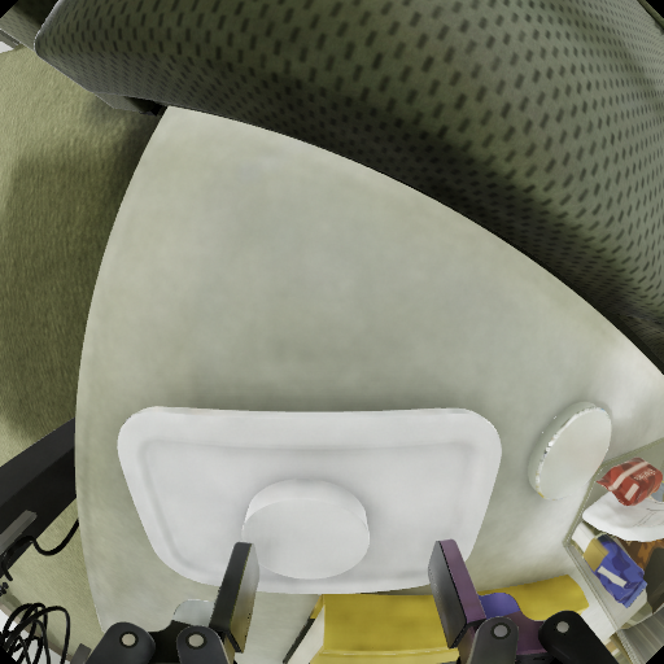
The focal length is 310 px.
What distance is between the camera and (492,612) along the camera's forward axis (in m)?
0.057

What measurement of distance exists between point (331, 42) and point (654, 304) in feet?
1.266

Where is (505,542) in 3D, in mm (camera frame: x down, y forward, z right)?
(145, 159, 119)

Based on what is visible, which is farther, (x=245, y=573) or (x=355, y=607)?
(x=355, y=607)

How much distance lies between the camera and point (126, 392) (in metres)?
0.134

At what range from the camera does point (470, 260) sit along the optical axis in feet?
0.417

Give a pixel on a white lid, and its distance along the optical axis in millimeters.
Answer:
[227,486], 111 millimeters

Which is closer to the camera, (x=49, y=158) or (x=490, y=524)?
(x=490, y=524)

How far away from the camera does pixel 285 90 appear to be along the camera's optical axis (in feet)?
0.616

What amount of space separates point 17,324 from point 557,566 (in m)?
1.155

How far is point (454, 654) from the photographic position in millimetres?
124

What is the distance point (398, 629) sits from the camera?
13.2cm

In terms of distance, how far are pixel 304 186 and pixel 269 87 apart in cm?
15.1

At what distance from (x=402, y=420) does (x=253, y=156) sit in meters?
0.121

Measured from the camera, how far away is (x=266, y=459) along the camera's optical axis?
0.109 metres

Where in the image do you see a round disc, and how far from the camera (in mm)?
[555,450], 134 mm

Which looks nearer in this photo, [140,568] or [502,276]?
[502,276]

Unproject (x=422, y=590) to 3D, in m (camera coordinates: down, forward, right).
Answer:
(0.185, 0.165, 0.064)

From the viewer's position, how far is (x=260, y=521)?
10.1 cm
